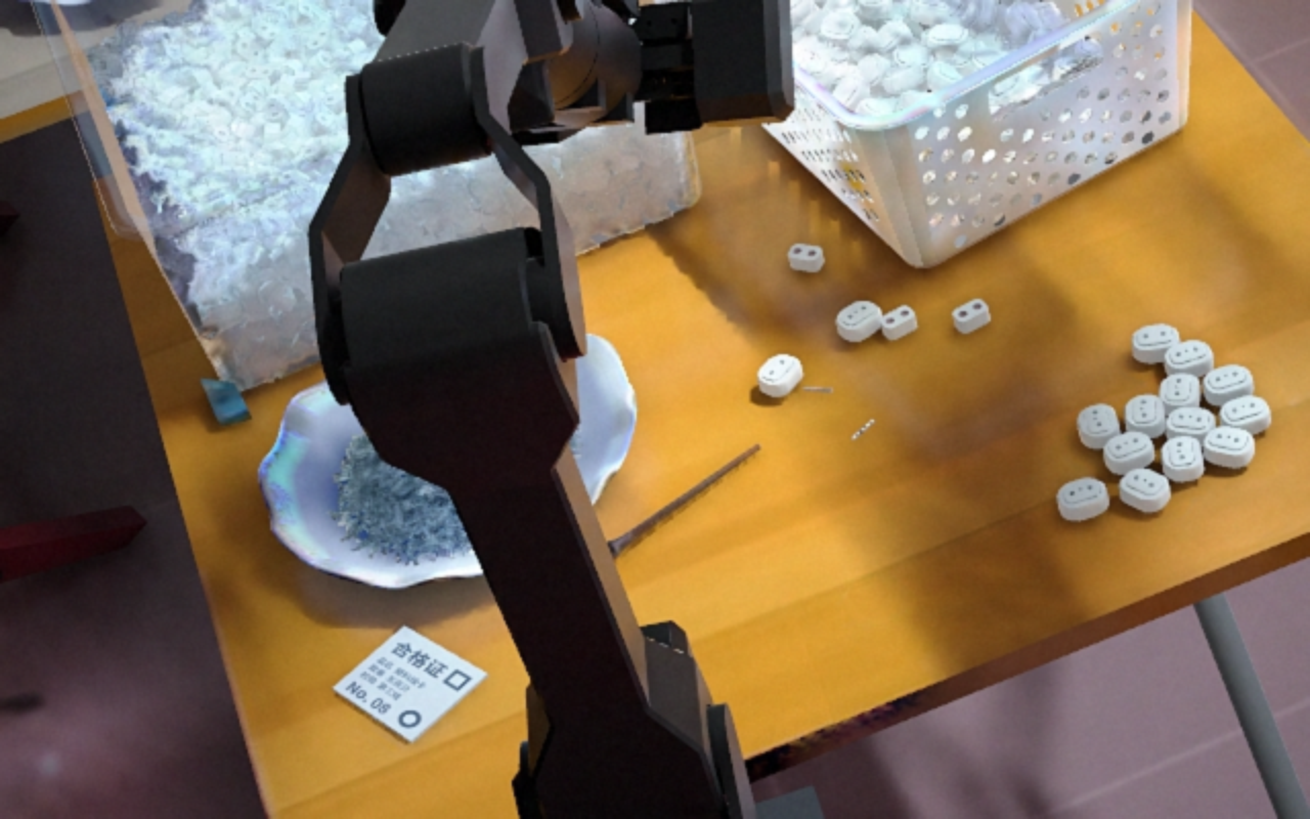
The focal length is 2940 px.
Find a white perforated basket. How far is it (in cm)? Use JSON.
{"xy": [913, 232], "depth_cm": 146.8}
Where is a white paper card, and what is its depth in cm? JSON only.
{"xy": [428, 676], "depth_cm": 136.4}
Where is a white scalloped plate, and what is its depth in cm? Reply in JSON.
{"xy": [289, 476], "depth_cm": 146.0}
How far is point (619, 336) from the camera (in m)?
1.507
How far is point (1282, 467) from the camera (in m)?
1.341
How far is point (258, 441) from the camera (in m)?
1.512
